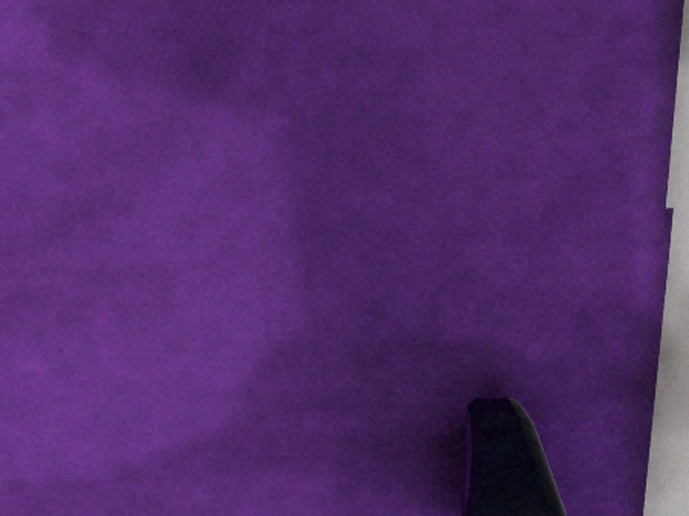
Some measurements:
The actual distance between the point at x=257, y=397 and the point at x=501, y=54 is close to 5.4 centimeters.
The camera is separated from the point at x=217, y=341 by 11.5 centimeters.
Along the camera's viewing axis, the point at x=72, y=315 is 11.0 centimeters out.
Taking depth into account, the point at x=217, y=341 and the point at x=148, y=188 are 2.2 centimeters apart.
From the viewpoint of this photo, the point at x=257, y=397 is 11.8 centimeters away.
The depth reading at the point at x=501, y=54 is 11.3 centimeters.
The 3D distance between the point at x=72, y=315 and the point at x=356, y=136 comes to 4.2 centimeters.
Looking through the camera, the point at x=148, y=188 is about 10.8 centimeters away.
